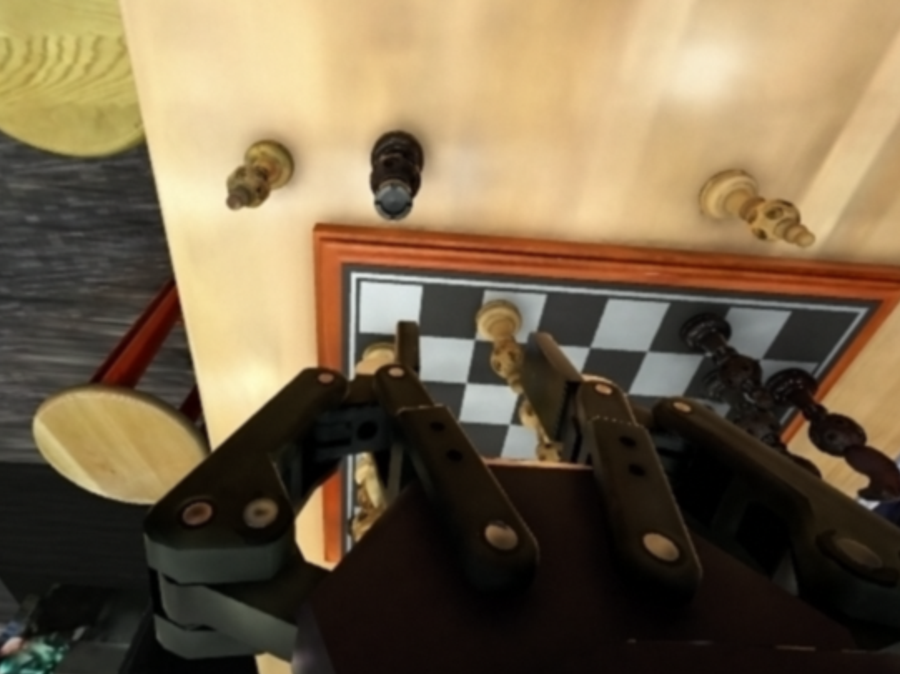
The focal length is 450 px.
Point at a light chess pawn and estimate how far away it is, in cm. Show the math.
Location: (767, 223)
Edge pixels: (705, 183), (815, 235)
Size in pixels = sqrt((815 - 705)^2 + (235 - 183)^2) = 122 px
True size ≈ 6.6 cm
Distance = focal length * true size / size in pixels = 450 * 6.6 / 122 = 24.3 cm
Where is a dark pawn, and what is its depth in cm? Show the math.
Location: (737, 378)
Edge pixels: (690, 317), (773, 400)
Size in pixels = sqrt((773 - 690)^2 + (400 - 317)^2) = 117 px
True size ≈ 6.6 cm
Distance = focal length * true size / size in pixels = 450 * 6.6 / 117 = 25.4 cm
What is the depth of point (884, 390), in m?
0.349
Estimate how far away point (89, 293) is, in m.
1.507
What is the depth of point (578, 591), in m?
0.069
